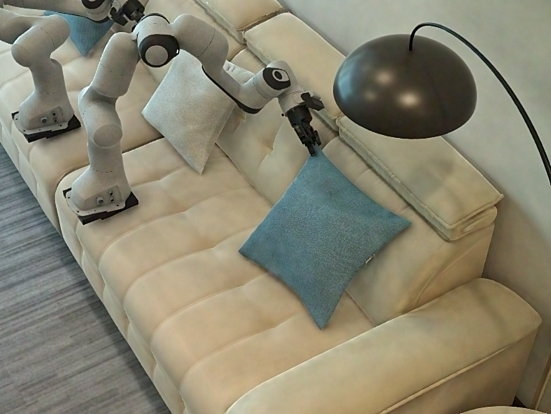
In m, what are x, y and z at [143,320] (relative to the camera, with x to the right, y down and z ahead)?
(-0.420, 0.361, 2.914)

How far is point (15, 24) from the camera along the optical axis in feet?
10.671

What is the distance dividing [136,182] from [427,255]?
1132 millimetres

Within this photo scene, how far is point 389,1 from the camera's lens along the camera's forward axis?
9.475 feet

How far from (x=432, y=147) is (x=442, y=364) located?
2.188 ft

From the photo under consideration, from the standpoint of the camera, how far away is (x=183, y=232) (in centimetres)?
311.1

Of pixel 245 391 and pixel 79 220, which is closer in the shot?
pixel 245 391

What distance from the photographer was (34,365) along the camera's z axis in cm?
319.1

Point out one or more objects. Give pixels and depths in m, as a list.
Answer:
- blue cushion (320, 204): 2.831 m
- black floor lamp (399, 80): 2.284 m

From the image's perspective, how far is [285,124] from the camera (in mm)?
3178

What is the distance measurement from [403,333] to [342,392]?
0.284 meters

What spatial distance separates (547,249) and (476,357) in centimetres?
37.4

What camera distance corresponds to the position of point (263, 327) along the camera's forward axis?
2830 mm

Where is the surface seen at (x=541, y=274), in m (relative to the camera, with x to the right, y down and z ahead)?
(0.788, 0.199, 2.721)

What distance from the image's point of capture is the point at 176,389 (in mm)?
2813

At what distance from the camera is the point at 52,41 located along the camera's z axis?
323.4cm

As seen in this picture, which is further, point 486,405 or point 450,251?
point 486,405

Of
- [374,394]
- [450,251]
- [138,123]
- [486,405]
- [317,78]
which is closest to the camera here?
[374,394]
